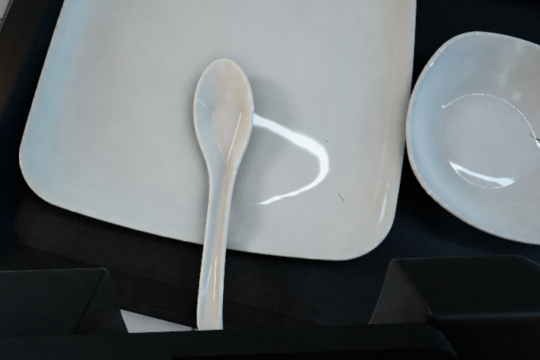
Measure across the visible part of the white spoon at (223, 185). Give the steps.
Actual size ≈ 13.8 cm
Edge pixels: (223, 58), (223, 289)
Apparent size = 289 − 58 = 231 px
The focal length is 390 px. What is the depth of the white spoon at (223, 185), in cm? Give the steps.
Distance from the camera = focal length × actual size ÷ apparent size = 390 × 13.8 ÷ 231 = 23.3 cm
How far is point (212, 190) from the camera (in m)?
0.24
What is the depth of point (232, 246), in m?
0.23
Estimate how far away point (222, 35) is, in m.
0.28
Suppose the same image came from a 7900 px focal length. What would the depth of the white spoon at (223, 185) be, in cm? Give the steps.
Distance from the camera = focal length × actual size ÷ apparent size = 7900 × 13.8 ÷ 231 = 471.9 cm
